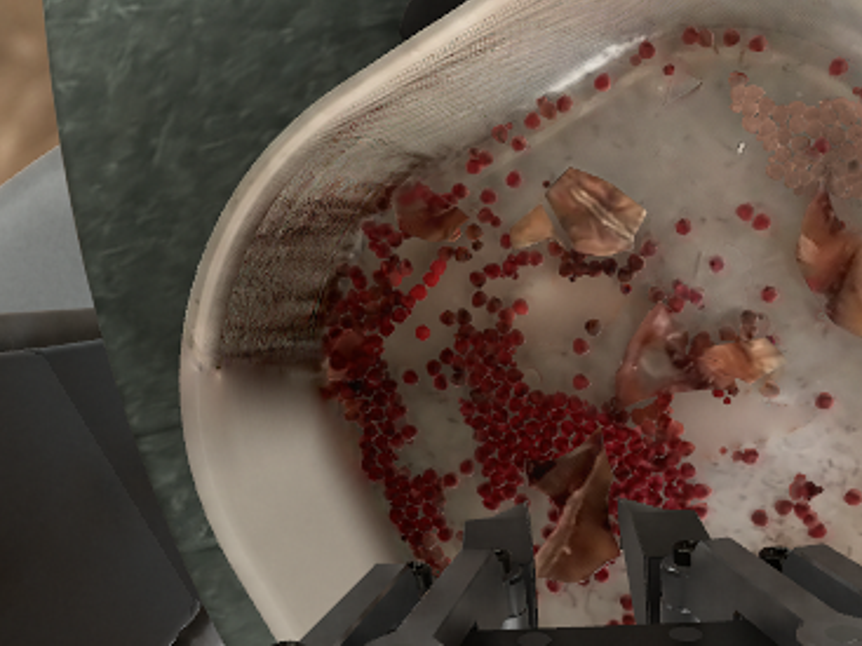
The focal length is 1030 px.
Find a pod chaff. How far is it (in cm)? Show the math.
Position in the image: (583, 499)
Edge pixels: (566, 455), (581, 582)
Apparent size = sqrt((581 - 566)^2 + (582 - 455)^2) = 128 px
Physical size ≈ 2.8 cm
Distance from the camera = focal length * physical size / apparent size = 1030 * 2.8 / 128 = 22.5 cm
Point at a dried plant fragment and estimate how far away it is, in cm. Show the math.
Position in the image: (438, 226)
Edge pixels: (392, 193), (452, 234)
Apparent size = sqrt((452 - 392)^2 + (234 - 193)^2) = 73 px
Physical size ≈ 2.0 cm
Distance from the camera = focal length * physical size / apparent size = 1030 * 2.0 / 73 = 28.2 cm
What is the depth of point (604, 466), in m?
0.23
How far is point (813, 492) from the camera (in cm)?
28.3
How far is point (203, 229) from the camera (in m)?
0.31
